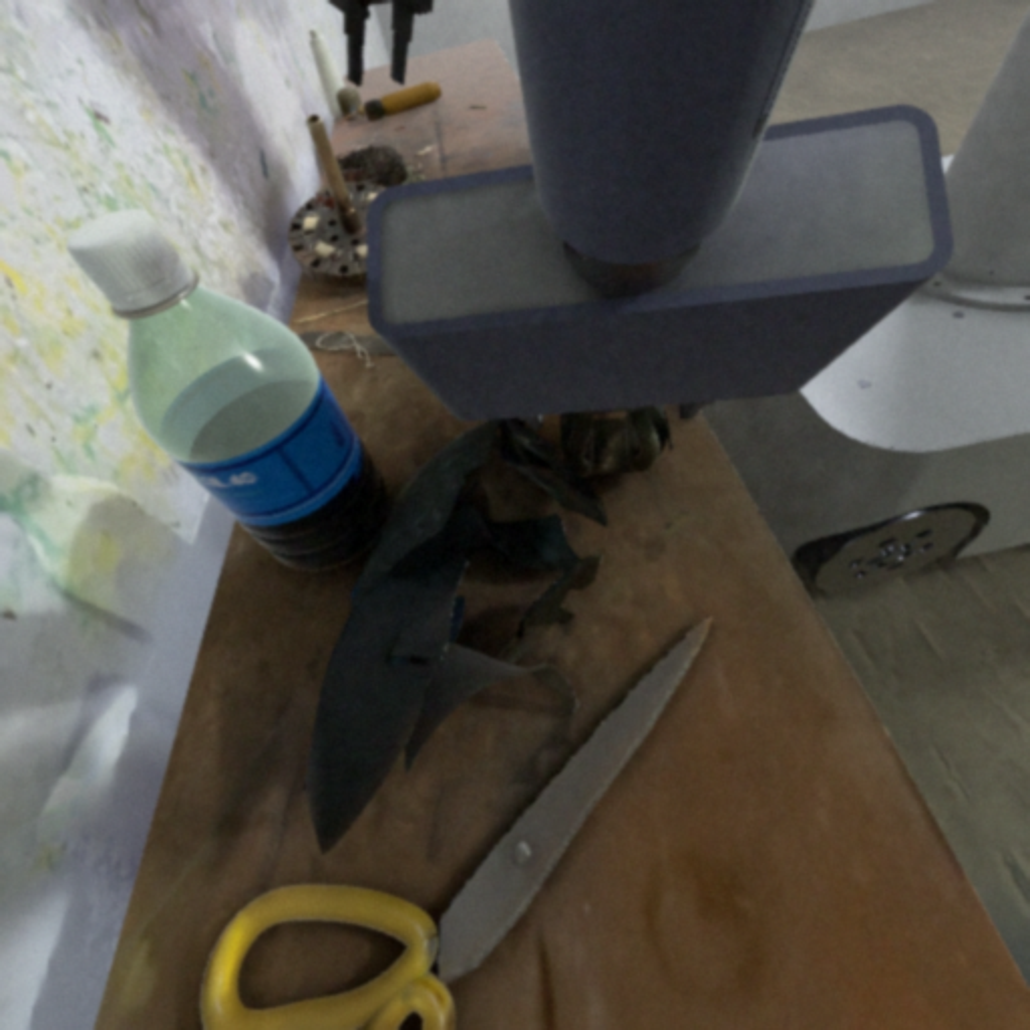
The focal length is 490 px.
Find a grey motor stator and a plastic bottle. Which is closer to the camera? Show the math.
Grey motor stator: at (324, 256), depth ≈ 48.8 cm
Plastic bottle: at (294, 481), depth ≈ 23.4 cm
Compare the depths: 23.4 < 48.8
Closer to the camera: plastic bottle
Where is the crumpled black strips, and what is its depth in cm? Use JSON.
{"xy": [379, 662], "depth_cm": 19.2}
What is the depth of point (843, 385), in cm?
53.6
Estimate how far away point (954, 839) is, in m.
0.540
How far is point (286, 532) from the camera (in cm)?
25.6
